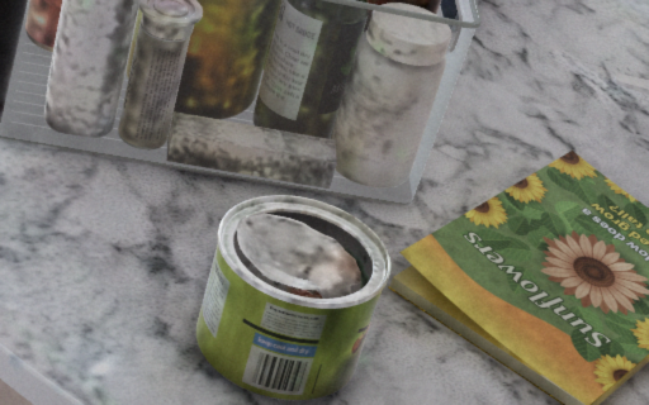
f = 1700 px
### Find the distance between the green magazine @ x=538, y=294 and pixel x=150, y=185. (in cm)
22.2

### Where along the depth axis is the green magazine @ x=538, y=294, counting from the camera? (in cm)
92.7

### Pixel x=459, y=234 or pixel x=506, y=12, farther from camera?
pixel x=506, y=12

### What's the distance from my viewpoint to pixel x=207, y=257? (in cm)
90.4

### What is the distance between the camera and pixel x=203, y=228? (in cm)
92.5

